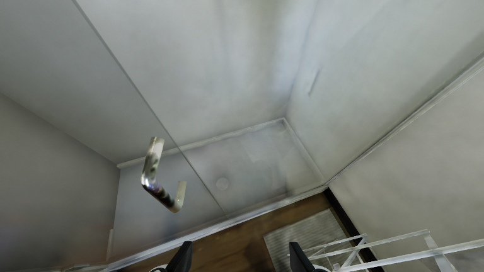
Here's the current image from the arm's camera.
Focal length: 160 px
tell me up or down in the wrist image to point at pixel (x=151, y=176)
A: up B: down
A

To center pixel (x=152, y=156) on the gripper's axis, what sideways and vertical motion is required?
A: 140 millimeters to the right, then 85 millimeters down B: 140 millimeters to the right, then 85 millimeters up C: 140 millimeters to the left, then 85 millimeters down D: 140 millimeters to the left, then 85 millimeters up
D

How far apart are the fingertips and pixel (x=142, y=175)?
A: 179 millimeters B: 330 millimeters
A

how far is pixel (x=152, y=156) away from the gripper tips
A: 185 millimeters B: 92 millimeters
A

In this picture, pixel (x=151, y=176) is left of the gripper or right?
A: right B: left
B

